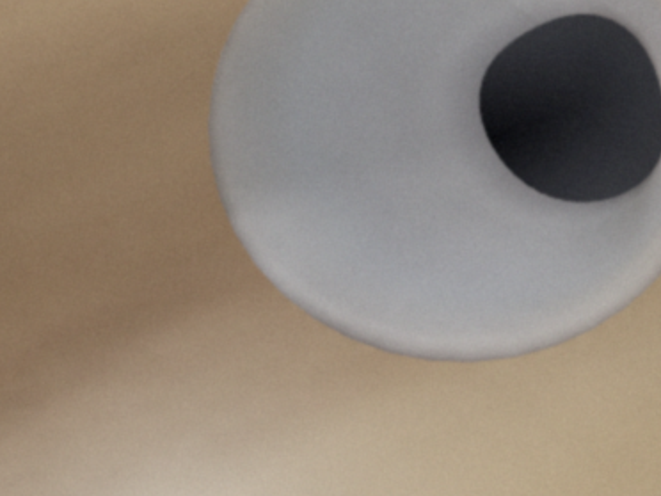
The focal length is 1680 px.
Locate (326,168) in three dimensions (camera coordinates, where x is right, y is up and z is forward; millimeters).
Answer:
(-1, 11, 223)

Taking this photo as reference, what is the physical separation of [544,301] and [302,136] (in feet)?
0.129

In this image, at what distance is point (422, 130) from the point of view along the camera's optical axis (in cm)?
22.4

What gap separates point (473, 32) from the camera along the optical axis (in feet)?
0.747

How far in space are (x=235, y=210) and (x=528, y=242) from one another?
39 mm

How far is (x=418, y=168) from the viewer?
0.222 metres

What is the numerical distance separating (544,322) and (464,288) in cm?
1.1

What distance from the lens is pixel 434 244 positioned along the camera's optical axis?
0.717 feet

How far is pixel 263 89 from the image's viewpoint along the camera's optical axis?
228mm

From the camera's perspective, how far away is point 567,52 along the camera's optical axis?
0.744 feet

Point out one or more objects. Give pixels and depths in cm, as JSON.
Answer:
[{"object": "white round disc", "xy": [464, 109], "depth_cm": 22.4}]

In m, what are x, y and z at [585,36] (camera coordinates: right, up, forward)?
(0.035, 0.029, 0.227)

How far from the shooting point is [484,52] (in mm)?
227

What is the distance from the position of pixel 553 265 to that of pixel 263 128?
0.043m

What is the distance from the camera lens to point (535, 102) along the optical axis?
22.5 centimetres
